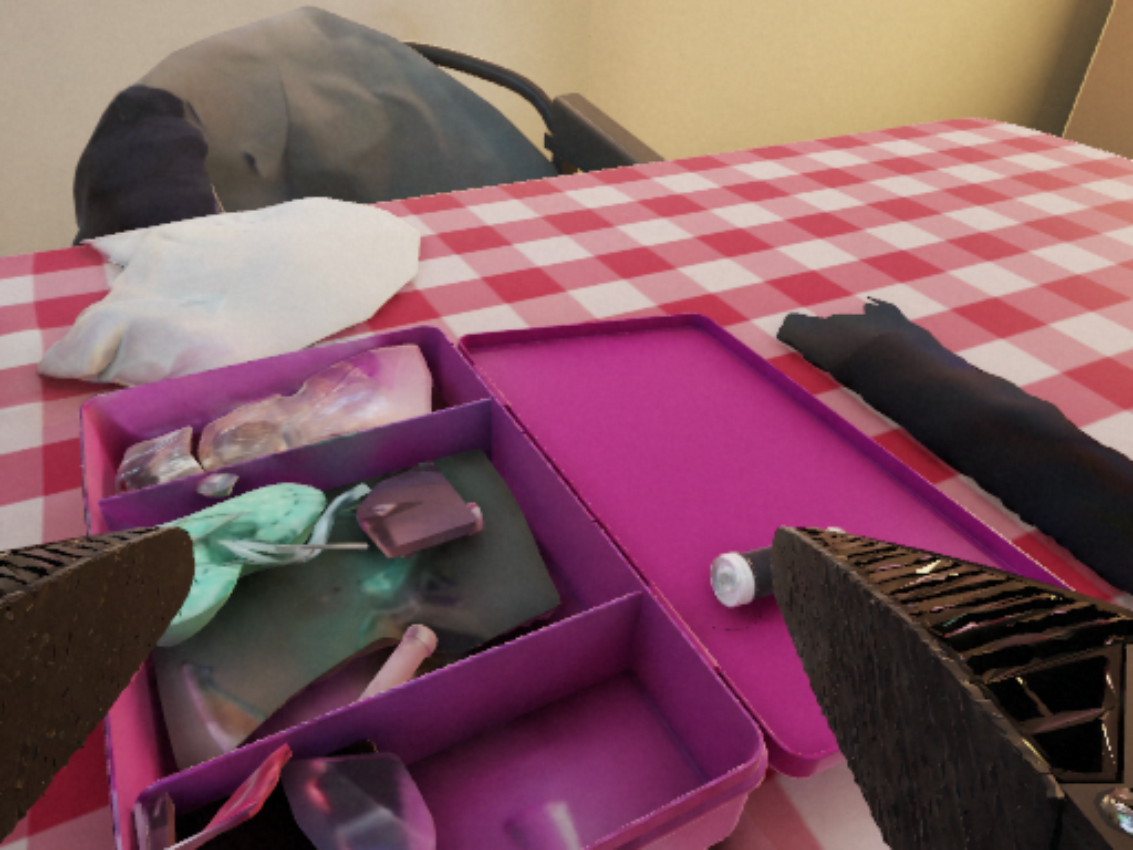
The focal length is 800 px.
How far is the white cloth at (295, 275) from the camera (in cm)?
51.8
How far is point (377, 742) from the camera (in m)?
0.256
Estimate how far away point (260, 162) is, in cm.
109.0
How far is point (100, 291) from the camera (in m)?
0.547
